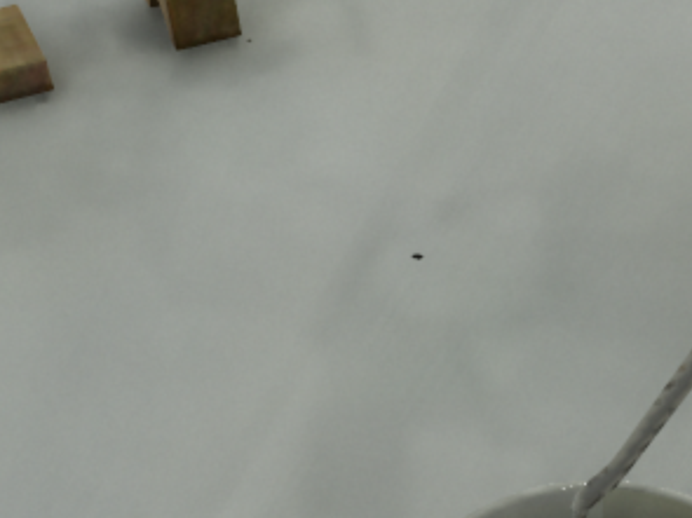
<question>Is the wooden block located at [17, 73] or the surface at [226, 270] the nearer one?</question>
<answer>surface at [226, 270]</answer>
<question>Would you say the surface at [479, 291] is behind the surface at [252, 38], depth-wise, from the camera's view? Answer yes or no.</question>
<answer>No.</answer>
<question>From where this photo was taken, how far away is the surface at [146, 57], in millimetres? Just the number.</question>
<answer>699</answer>
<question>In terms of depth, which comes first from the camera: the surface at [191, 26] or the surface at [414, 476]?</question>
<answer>surface at [414, 476]</answer>
